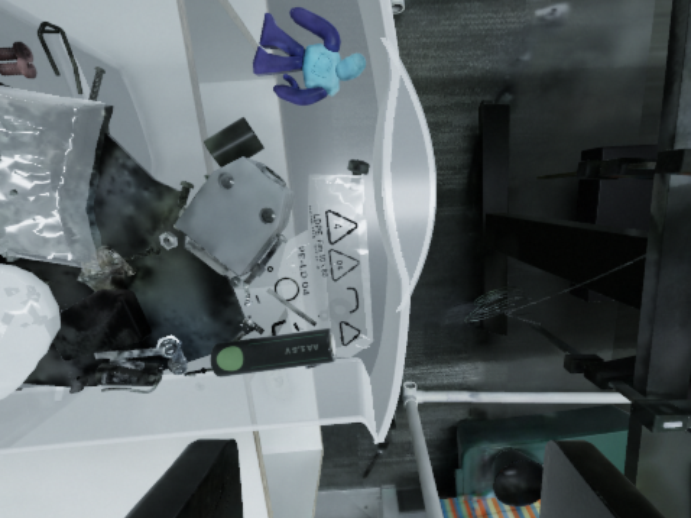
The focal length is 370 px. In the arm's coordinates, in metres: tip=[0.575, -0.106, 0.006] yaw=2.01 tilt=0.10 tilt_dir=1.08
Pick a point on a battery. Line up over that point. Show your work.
Battery: at (301, 350)
Spot straight below the gripper: (371, 318)
Offset right in the picture ≈ -0.028 m
Offset up in the picture ≈ -0.010 m
Picture right, in the arm's axes = (cos(yaw), sin(yaw)) = (cos(2.01), sin(2.01)) = (-0.425, 0.905)
Picture up, in the arm's axes = (-sin(yaw), cos(yaw)) = (-0.905, -0.425)
Move = offset right × picture right + offset up × picture up = -0.028 × (-0.425, 0.905) + (-0.010) × (-0.905, -0.425) = (0.021, -0.021) m
Target = tip + move = (0.575, -0.106) + (0.021, -0.021) = (0.596, -0.127) m
Distance to move = √(0.021² + (-0.021)²) = 0.030 m
Lined up already (within 0.02 m)? 0.030 ≥ 0.02, so no
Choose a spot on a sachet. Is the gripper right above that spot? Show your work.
Sachet: at (323, 278)
Spot straight below the gripper: (371, 318)
Offset right in the picture ≈ -0.020 m
Offset up in the picture ≈ 0.017 m
Picture right, in the arm's axes = (cos(yaw), sin(yaw)) = (cos(2.01), sin(2.01)) = (-0.425, 0.905)
Picture up, in the arm's axes = (-sin(yaw), cos(yaw)) = (-0.905, -0.425)
Move = offset right × picture right + offset up × picture up = -0.020 × (-0.425, 0.905) + 0.017 × (-0.905, -0.425) = (-0.007, -0.025) m
Target = tip + move = (0.575, -0.106) + (-0.007, -0.025) = (0.568, -0.131) m
Distance to move = √((-0.007)² + (-0.025)²) = 0.026 m
Lined up (within 0.02 m)? 0.026 ≥ 0.02, so no
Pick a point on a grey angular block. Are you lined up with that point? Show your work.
Grey angular block: at (245, 200)
Spot straight below the gripper: (371, 318)
Offset right in the picture ≈ -0.044 m
Offset up in the picture ≈ 0.048 m
Picture right, in the arm's axes = (cos(yaw), sin(yaw)) = (cos(2.01), sin(2.01)) = (-0.425, 0.905)
Picture up, in the arm's axes = (-sin(yaw), cos(yaw)) = (-0.905, -0.425)
Move = offset right × picture right + offset up × picture up = -0.044 × (-0.425, 0.905) + 0.048 × (-0.905, -0.425) = (-0.025, -0.060) m
Target = tip + move = (0.575, -0.106) + (-0.025, -0.060) = (0.550, -0.166) m
Distance to move = √((-0.025)² + (-0.060)²) = 0.065 m
Lined up (within 0.02 m)? 0.065 ≥ 0.02, so no
